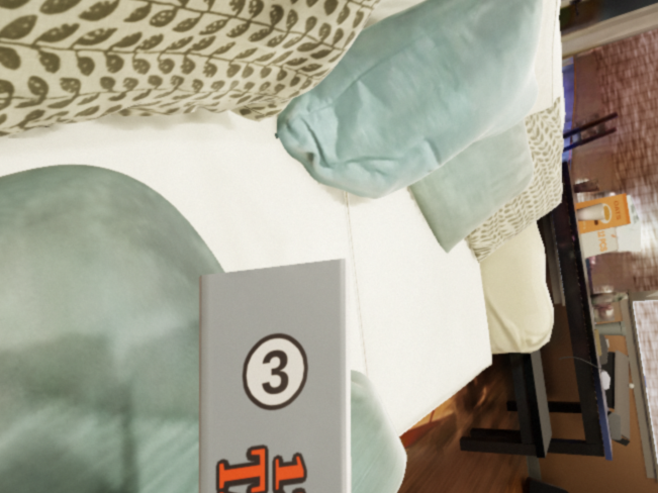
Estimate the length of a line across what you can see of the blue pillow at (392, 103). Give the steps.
Real span ≈ 39.7 cm
Endpoints: (295, 159), (542, 18)
Apparent span = √((542 - 295)² + (159 - 18)²) = 284 px
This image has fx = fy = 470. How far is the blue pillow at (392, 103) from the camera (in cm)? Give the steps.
Depth = focal length · real span / apparent span = 470 · 39.7 / 284 = 65.7 cm
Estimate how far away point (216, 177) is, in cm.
53.2
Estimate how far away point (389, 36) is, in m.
0.623
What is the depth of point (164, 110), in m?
0.412
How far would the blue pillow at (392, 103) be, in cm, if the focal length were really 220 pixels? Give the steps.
Depth = focal length · real span / apparent span = 220 · 39.7 / 284 = 30.8 cm
